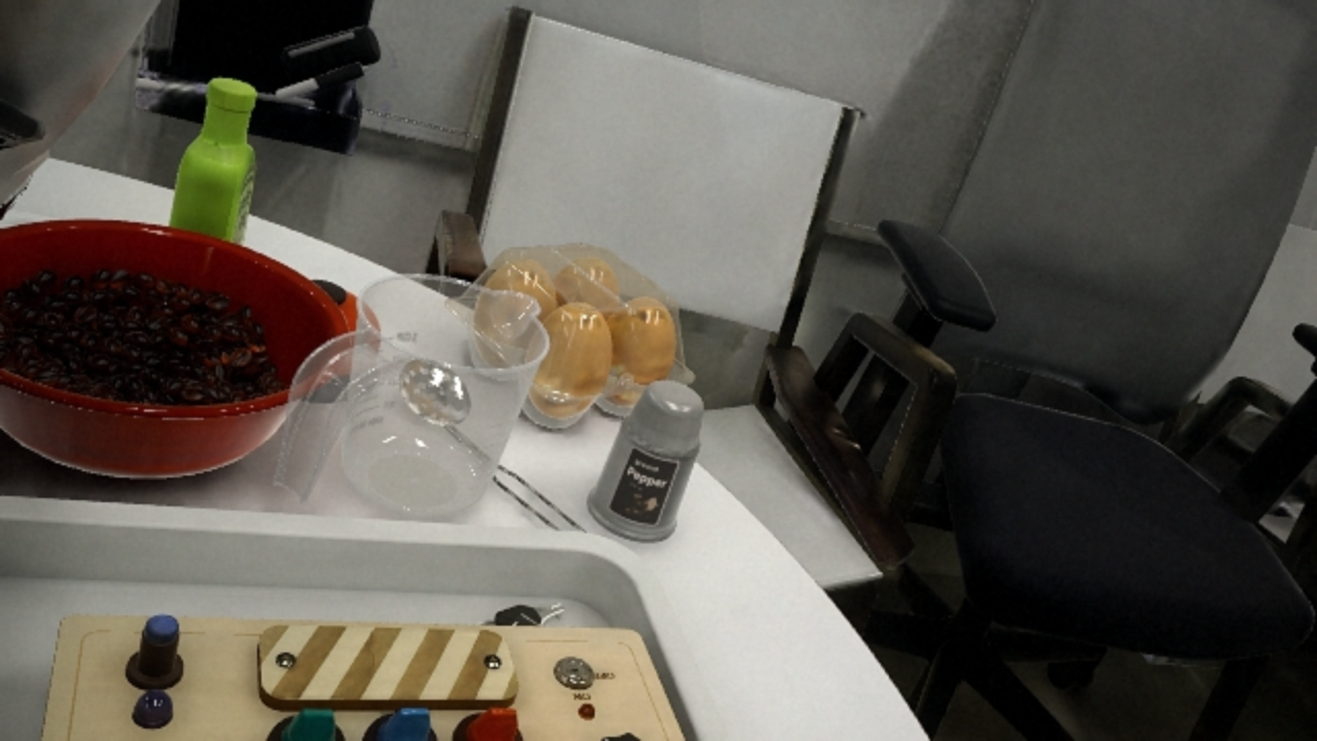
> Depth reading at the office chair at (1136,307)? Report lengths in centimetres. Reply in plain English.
153.2cm, roughly.
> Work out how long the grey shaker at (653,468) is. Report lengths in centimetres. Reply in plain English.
7.7cm.
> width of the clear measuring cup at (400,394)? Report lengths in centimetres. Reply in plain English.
Best guess: 9.5cm.
